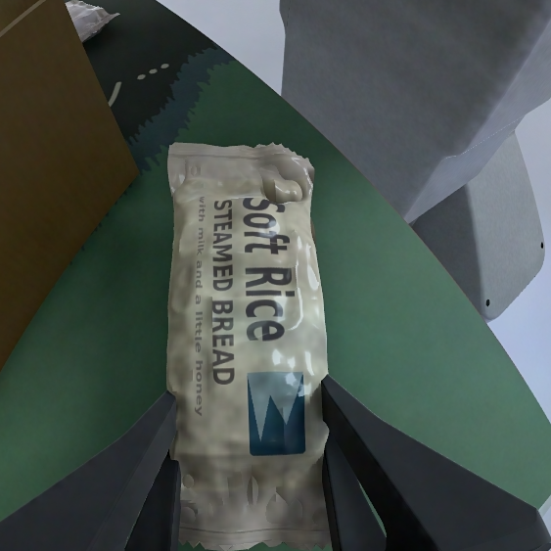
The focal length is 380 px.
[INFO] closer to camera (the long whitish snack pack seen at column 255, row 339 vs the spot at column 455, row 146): the long whitish snack pack seen at column 255, row 339
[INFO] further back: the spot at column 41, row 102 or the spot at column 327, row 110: the spot at column 327, row 110
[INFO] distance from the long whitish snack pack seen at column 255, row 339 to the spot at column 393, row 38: 0.20m
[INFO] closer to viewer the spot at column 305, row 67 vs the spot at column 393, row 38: the spot at column 393, row 38
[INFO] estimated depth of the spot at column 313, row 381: 0.10m
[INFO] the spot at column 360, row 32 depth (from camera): 0.21m
